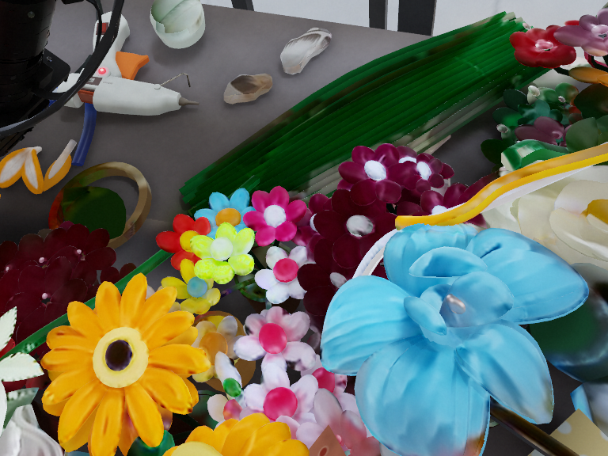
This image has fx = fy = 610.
I'm trying to figure out how much farther back the yellow white strip @ [516, 186] is than the blue flower @ [422, 375]. Any idea?
Answer:
5.6 cm
Of the multicolour small flower bouquet @ [223, 229] and pixel [549, 266], which lies nearer to the camera?
Answer:
pixel [549, 266]
Find the depth of pixel [450, 449].
Answer:
21.6 cm
Does pixel [516, 129] fall at a range of less than 100 cm from the camera? Answer yes or no.
Answer:
yes
